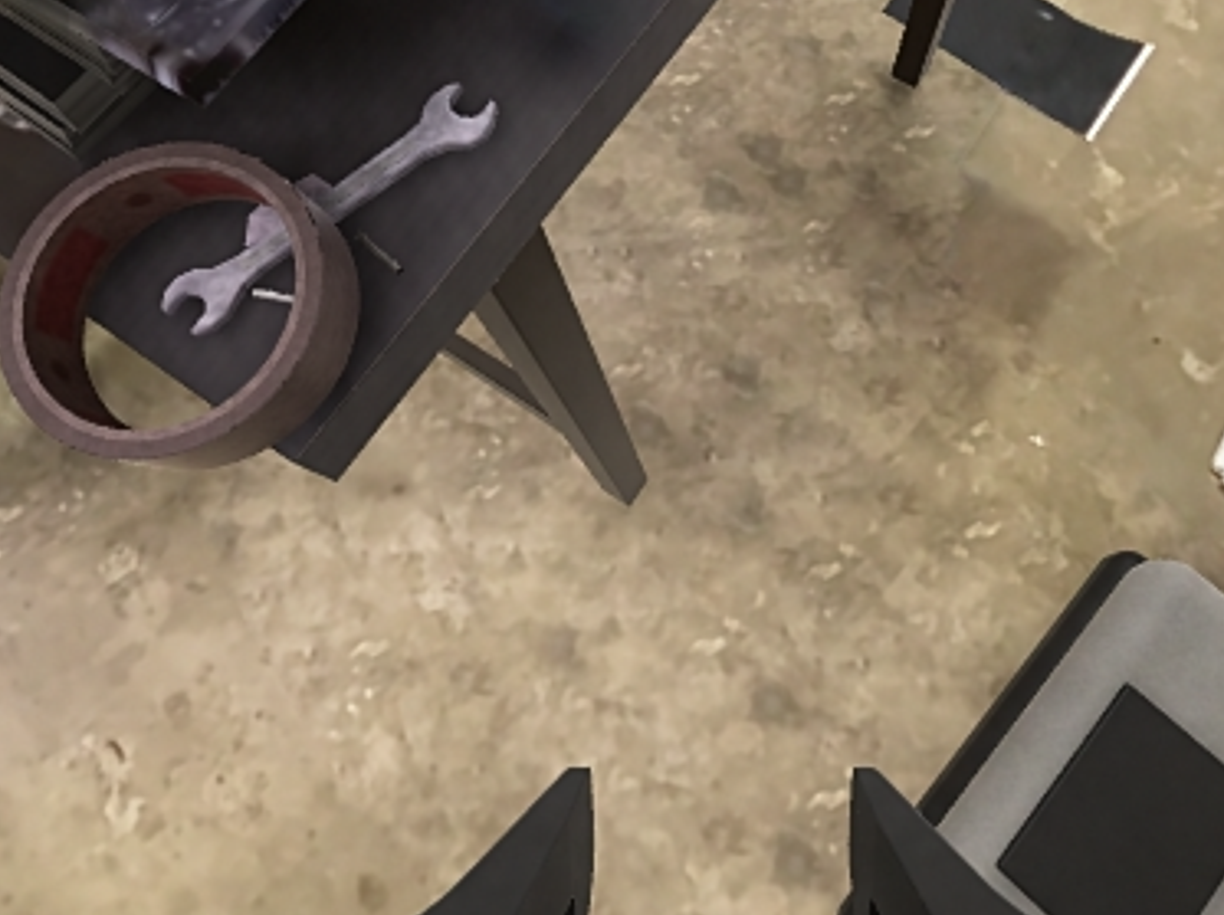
Question: Does the tape roll near column 34, row 368 measure wider than 200 millimeters across? Answer yes or no.
Answer: No

Question: How distant is the black board near column 992, row 14 from the silver wrench near column 461, row 132? Tell me briefly.
Answer: Straight line: 1145 millimeters.

Question: what depth is the black board near column 992, row 14 at
Tell me briefly.
Answer: It's 1255 millimeters away.

